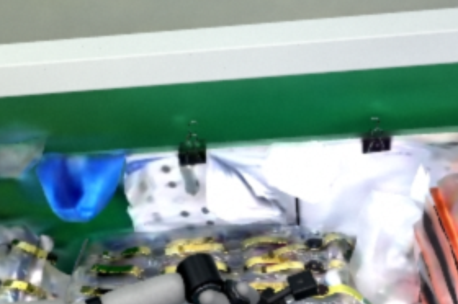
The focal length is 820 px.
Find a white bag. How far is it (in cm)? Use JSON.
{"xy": [226, 175], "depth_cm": 158.8}
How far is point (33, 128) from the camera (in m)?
1.693
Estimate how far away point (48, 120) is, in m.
1.681
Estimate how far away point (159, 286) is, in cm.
120.9
